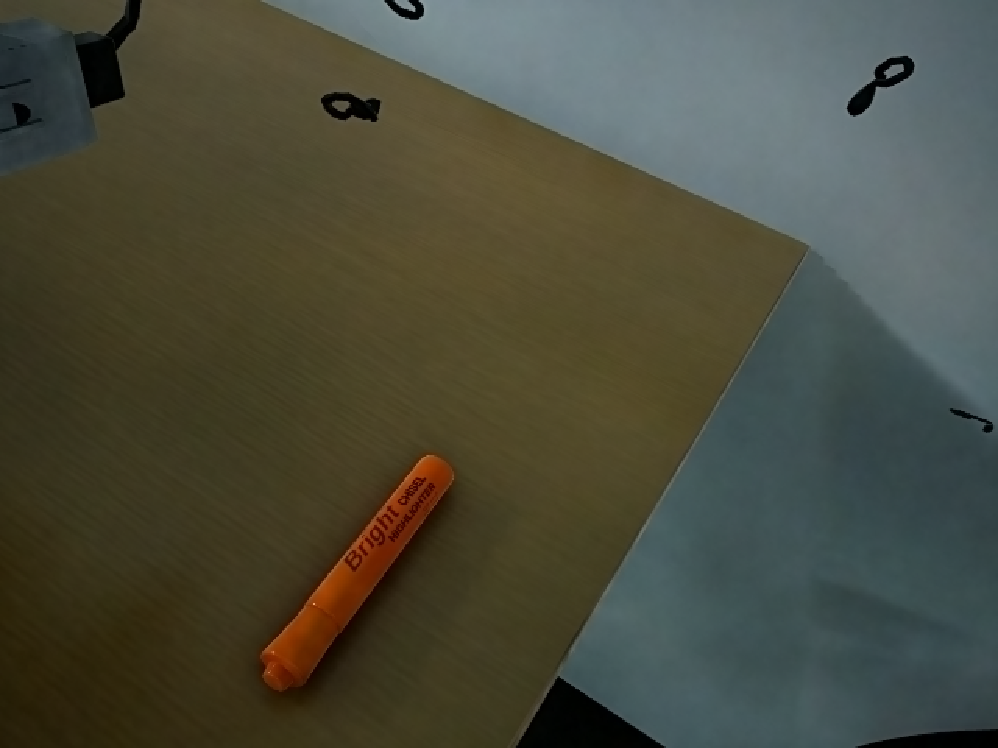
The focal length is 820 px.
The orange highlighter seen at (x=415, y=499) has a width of 1.7 centimetres.
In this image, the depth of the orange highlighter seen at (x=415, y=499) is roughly 36.1 centimetres.
